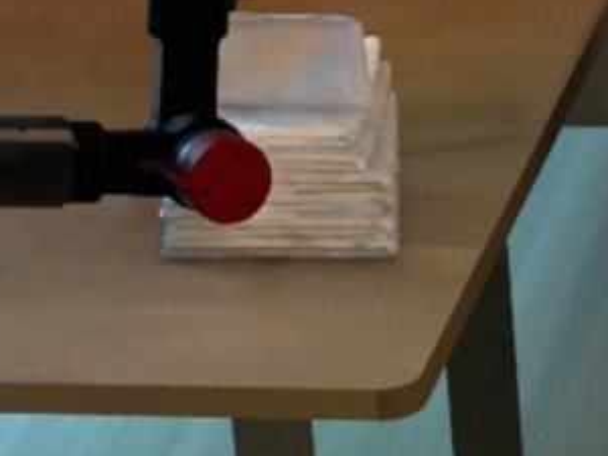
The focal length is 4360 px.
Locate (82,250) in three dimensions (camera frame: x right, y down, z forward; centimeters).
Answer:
(-17.6, 1.8, 347.2)

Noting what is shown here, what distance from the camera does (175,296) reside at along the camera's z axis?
337.1 centimetres

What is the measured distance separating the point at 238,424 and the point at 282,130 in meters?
0.365

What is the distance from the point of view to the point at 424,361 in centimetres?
322.2

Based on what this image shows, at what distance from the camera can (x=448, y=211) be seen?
3.480 m

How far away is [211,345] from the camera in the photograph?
129.19 inches

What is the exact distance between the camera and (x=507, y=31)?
3.847 m

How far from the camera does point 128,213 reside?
139.12 inches

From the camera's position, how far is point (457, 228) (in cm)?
344.8

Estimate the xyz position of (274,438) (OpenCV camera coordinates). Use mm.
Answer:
(-25, 178, 3699)

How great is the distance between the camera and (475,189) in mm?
3518

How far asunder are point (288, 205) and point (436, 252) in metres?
0.123

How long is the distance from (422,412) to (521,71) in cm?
116.8

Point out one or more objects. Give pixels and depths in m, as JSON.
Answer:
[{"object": "folded white towel", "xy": [290, 63], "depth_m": 3.458}]
